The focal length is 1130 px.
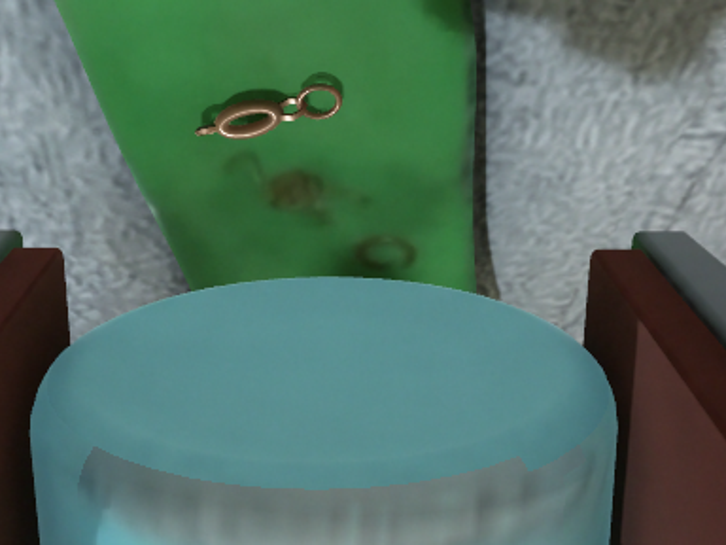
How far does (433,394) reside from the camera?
6.5 cm

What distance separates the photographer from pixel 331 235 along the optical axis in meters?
0.129

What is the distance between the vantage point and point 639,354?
0.203 ft

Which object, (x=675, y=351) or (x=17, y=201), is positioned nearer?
(x=675, y=351)

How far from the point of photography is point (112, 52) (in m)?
0.112

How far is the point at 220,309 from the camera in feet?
0.258

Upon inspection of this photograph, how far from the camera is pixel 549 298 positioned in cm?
14.5

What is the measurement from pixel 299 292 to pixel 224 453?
27 millimetres

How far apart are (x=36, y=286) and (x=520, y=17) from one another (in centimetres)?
6.4

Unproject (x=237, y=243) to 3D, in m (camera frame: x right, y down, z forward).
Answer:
(-0.015, -0.003, 0.130)

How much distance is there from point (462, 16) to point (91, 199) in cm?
5.0

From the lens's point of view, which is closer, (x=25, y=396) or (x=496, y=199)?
(x=25, y=396)

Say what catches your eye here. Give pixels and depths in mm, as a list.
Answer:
- small metal link (241, 129): 116 mm

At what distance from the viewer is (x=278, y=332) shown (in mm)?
75

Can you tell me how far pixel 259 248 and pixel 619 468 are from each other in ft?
0.237

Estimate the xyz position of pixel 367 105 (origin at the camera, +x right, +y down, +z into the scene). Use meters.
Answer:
(0.000, -0.017, 0.116)

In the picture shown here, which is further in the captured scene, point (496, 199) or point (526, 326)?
point (496, 199)

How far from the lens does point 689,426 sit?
0.175ft
